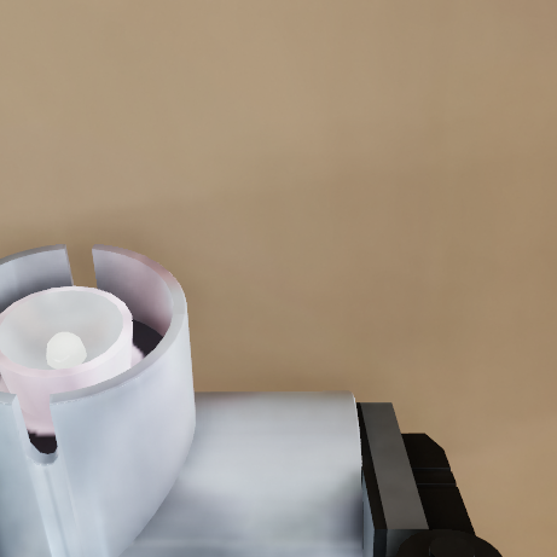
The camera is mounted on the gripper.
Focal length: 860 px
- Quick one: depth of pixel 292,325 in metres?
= 0.138
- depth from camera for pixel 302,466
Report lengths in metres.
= 0.116
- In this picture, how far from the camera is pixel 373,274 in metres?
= 0.132
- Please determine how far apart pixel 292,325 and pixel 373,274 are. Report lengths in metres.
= 0.016
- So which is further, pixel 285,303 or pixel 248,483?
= pixel 285,303
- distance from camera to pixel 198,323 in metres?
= 0.138
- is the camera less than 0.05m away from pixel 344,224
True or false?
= False
